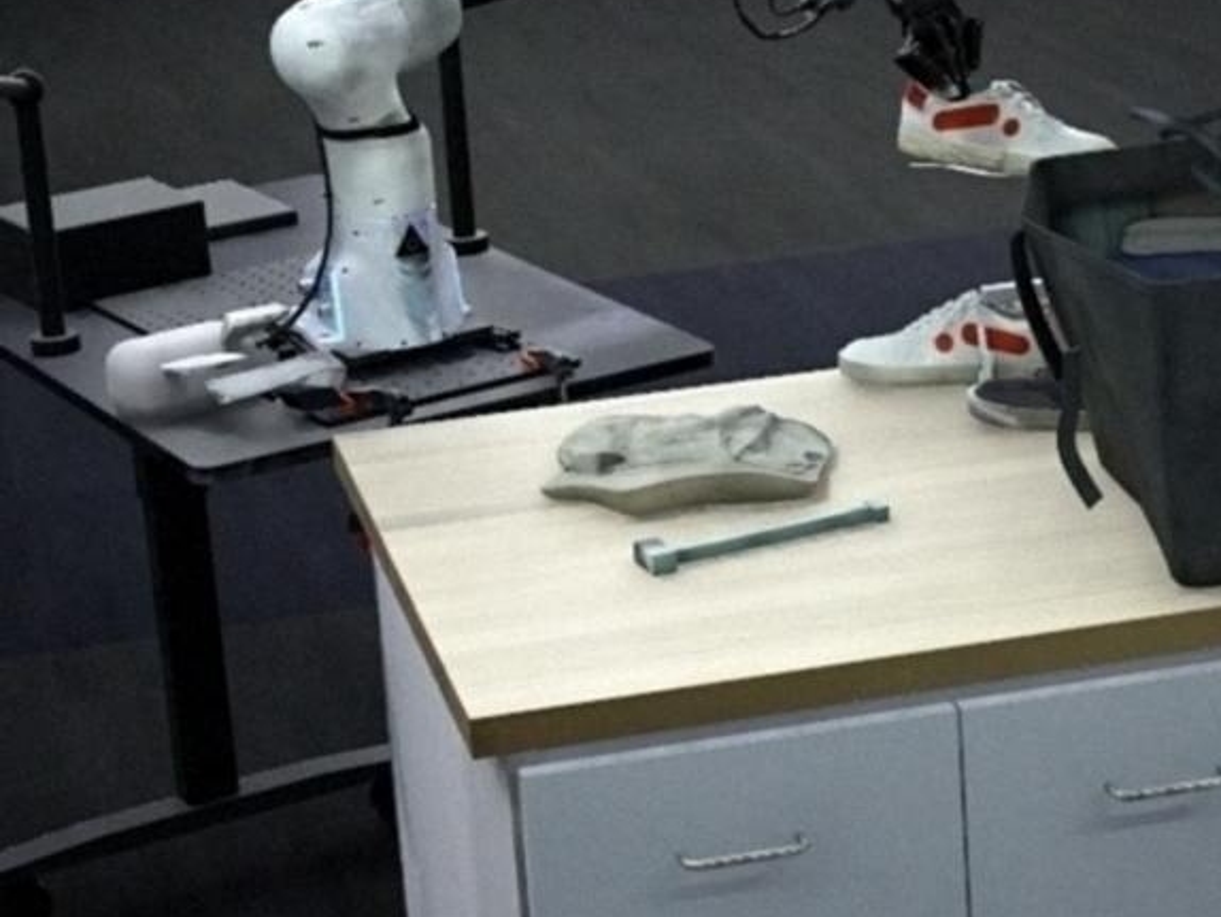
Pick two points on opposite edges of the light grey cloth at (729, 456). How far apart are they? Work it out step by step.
Real span ≈ 25.8 cm
Edges: (563, 470), (831, 449)
Span in the image = sqrt((831 - 563)^2 + (470 - 449)^2) = 269 px
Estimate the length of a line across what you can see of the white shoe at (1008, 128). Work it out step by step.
Real span ≈ 18.9 cm
Edges: (900, 126), (1078, 130)
Span in the image = sqrt((1078 - 900)^2 + (130 - 126)^2) = 178 px
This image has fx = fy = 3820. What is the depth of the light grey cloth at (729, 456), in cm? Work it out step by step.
Distance = focal length * real span / span in the image = 3820 * 25.8 / 269 = 366.4 cm
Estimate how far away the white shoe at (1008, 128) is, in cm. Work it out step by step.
Distance = focal length * real span / span in the image = 3820 * 18.9 / 178 = 405.6 cm
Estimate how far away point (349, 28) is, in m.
3.933
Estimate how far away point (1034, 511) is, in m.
3.501
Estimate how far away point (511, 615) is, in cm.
331.7
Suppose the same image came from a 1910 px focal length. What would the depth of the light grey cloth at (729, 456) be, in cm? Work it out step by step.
Distance = focal length * real span / span in the image = 1910 * 25.8 / 269 = 183.2 cm
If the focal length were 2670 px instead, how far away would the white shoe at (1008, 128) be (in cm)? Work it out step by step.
Distance = focal length * real span / span in the image = 2670 * 18.9 / 178 = 283.5 cm
